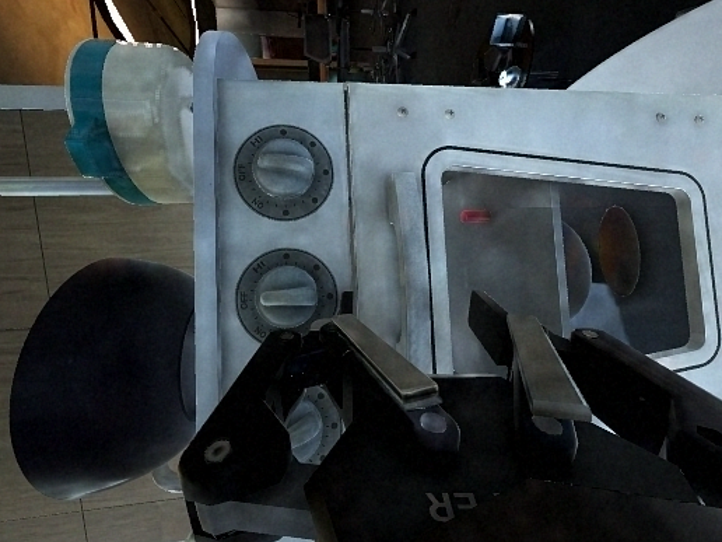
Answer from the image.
**What distance separates the black wok at (88, 397) from the white pot at (137, 90), in cm?**
around 18.8cm

**What distance separates the spot at pixel (591, 439) from the spot at pixel (128, 304), in cm?**
around 23.3cm

**What distance separates the spot at pixel (98, 94) from the spot at pixel (316, 279), in cm?**
around 18.4cm

**What distance separates the spot at pixel (81, 171) from the spot at pixel (628, 161), in cm?**
around 36.5cm

